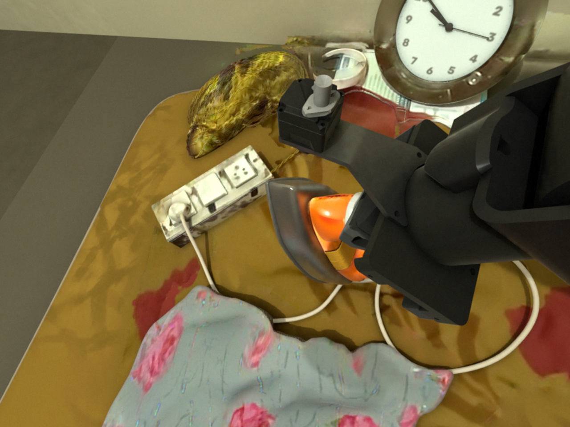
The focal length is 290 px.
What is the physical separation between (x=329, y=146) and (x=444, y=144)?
0.05 meters

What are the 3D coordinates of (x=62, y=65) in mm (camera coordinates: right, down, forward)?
(-631, -419, 821)

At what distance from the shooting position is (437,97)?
0.55 meters

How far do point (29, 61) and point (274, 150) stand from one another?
0.84m

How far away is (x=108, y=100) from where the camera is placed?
73.6cm

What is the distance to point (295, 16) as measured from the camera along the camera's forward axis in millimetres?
640

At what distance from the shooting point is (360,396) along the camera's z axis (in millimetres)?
370

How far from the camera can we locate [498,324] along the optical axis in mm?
418

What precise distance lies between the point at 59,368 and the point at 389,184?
0.62m

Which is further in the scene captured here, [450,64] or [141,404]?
[450,64]

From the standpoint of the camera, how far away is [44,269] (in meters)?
0.58

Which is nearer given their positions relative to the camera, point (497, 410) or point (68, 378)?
point (497, 410)

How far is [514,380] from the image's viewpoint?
39.0 cm

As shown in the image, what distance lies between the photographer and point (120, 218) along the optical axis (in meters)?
0.59

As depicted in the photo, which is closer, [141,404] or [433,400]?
[433,400]

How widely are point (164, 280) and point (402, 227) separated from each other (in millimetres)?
478

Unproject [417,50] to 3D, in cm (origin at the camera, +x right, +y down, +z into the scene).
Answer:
(24.5, -30.1, 53.5)
